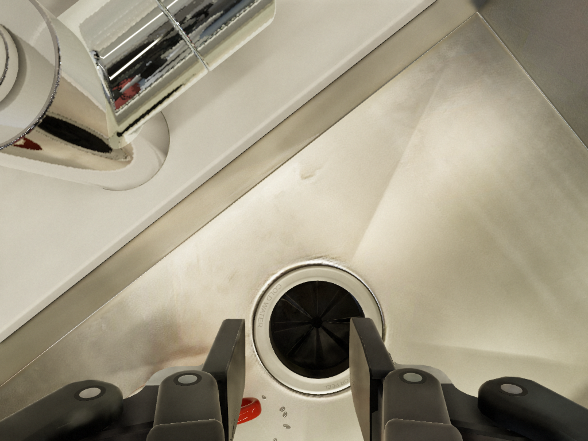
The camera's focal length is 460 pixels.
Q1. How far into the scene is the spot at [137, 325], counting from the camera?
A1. Approximately 41.0 centimetres.

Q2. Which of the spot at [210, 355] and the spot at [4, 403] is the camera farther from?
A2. The spot at [4, 403].

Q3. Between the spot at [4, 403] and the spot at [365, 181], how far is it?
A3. Approximately 37.5 centimetres.

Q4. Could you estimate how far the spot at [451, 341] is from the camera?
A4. Approximately 41.0 centimetres.

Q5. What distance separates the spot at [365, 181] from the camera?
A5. Approximately 40.9 centimetres.

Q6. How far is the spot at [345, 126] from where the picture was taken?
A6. Approximately 40.4 centimetres.

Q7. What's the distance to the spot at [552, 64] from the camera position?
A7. Approximately 36.5 centimetres.

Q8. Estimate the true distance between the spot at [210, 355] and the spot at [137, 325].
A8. Approximately 32.4 centimetres.

